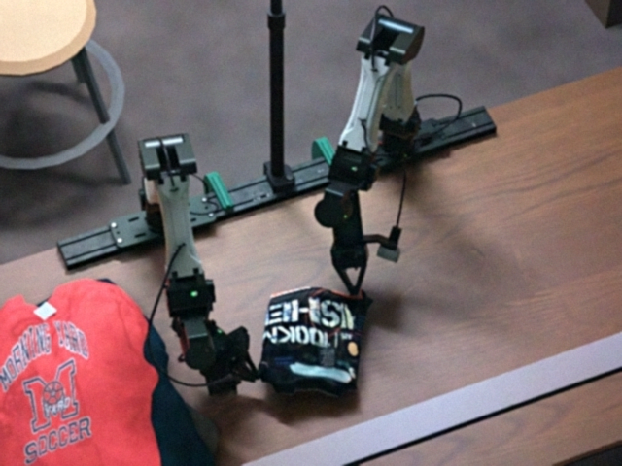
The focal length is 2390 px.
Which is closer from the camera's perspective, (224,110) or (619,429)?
(619,429)

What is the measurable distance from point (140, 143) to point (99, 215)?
135.9cm

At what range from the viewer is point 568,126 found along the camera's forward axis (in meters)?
4.811

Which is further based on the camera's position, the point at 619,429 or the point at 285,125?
the point at 285,125

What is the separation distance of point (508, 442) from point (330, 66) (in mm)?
1735

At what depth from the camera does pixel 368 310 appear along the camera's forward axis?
14.874 ft

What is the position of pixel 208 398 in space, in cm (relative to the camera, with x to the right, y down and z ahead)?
(-18.9, 30.6, 441.0)

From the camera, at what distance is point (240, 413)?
439.1 cm

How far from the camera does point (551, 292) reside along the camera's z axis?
4.563 meters

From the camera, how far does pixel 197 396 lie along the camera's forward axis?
4.412 m

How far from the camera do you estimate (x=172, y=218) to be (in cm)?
420.5

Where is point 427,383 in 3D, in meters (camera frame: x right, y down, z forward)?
(0.216, 0.281, 4.434)

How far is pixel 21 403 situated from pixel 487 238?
3.161 ft

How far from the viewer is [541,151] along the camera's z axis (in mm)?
4771

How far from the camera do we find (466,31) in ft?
19.506

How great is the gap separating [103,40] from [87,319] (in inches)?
62.18

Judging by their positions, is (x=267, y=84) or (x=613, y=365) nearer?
(x=613, y=365)
